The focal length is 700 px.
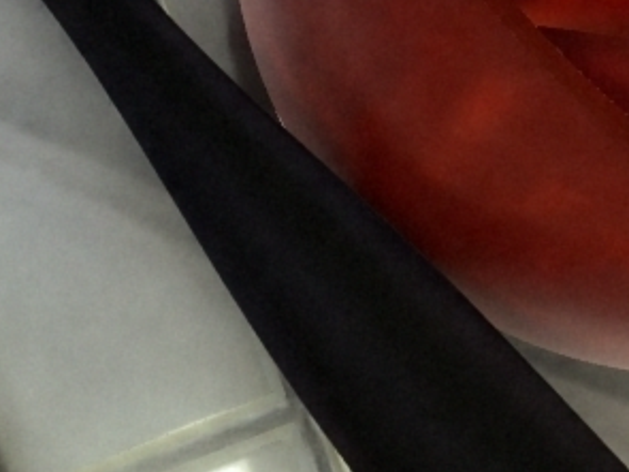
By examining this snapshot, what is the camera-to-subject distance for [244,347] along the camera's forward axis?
0.110 metres

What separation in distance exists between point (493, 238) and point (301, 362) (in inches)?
1.03

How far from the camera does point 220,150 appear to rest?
8.1 cm

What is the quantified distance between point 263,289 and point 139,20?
3.6cm

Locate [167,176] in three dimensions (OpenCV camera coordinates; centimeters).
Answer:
(-1.8, -0.7, 8.2)

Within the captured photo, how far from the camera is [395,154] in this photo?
0.226ft

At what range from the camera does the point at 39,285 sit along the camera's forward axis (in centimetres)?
10.6

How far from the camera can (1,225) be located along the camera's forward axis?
0.349 feet

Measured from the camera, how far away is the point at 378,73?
6.1 centimetres

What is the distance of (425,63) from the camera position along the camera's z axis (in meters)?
0.054

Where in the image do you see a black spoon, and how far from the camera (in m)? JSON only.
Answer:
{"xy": [433, 396], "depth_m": 0.078}

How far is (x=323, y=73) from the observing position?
0.072 meters

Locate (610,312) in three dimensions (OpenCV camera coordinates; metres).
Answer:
(0.027, 0.007, 0.068)
